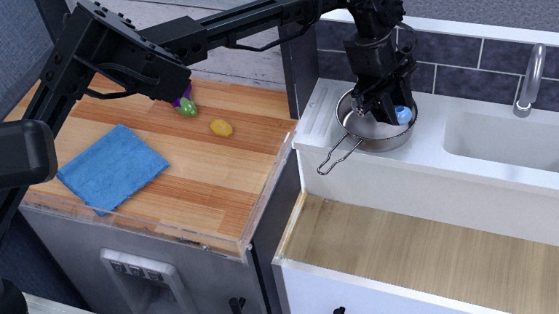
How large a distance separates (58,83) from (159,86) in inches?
2.74

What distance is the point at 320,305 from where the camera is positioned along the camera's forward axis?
810 mm

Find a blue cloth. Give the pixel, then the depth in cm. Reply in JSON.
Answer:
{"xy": [116, 161], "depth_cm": 74.5}

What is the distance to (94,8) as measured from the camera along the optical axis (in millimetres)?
444

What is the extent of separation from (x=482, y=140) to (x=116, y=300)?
0.595 m

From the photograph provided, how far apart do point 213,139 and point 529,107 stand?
0.384 m

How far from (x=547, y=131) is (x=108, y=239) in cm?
56.2

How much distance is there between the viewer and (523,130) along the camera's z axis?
734 millimetres

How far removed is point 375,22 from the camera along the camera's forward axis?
0.618 meters

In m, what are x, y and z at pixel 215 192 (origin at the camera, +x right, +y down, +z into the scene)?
(-0.074, 0.041, 0.703)

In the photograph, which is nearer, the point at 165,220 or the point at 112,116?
the point at 165,220

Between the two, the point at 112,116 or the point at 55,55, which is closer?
the point at 55,55

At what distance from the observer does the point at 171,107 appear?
0.808m

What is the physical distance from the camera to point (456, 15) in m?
1.836

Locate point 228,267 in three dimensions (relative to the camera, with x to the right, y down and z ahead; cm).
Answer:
(-6.2, 13.3, 72.7)

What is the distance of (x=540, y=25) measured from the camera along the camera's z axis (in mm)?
1762

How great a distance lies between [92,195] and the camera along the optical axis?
0.712 m

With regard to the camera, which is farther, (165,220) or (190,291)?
(190,291)
